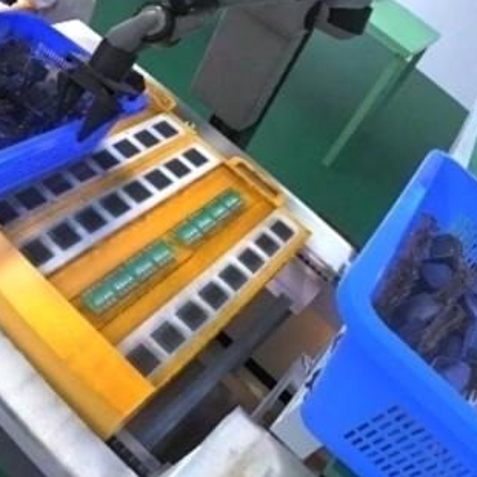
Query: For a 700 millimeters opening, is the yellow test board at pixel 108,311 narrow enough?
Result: Yes.
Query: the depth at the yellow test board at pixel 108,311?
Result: 757 millimeters.
